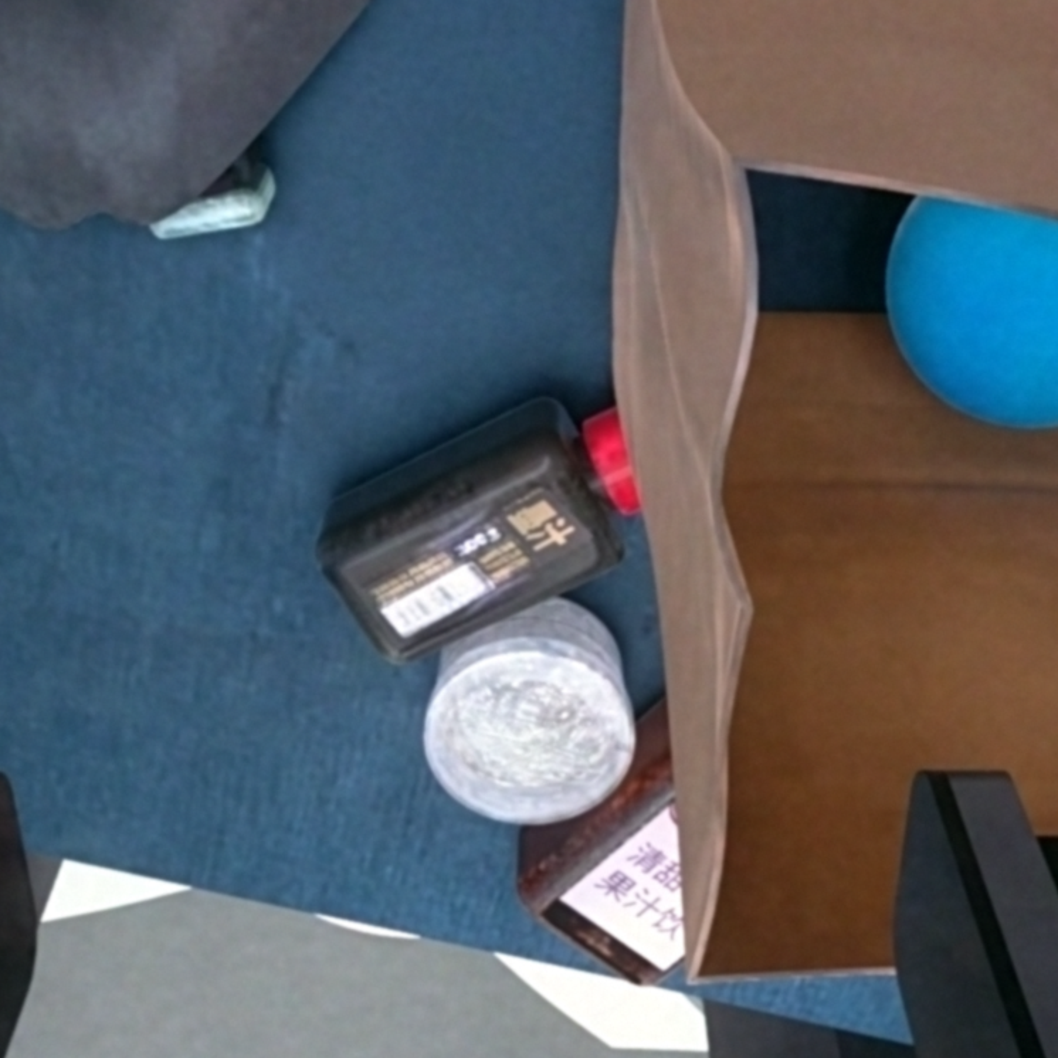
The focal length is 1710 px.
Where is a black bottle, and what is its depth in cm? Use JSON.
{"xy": [441, 519], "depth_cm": 43.3}
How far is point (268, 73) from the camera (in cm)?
39.2
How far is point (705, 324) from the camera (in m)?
0.20
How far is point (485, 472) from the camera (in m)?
0.43
